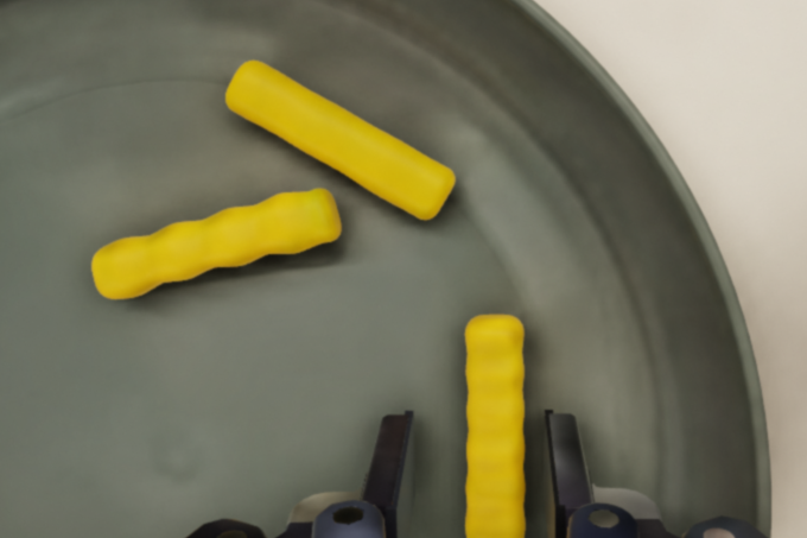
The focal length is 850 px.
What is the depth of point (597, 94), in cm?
16.5
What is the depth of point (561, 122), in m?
0.176
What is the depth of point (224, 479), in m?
0.193
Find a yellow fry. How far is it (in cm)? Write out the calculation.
Position in the image: (495, 364)
Opposite edges: (467, 438), (524, 438)
Apparent size = 524 - 467 = 57 px
Real size ≈ 1.2 cm
Depth = focal length · real size / apparent size = 850 · 1.2 / 57 = 17.9 cm
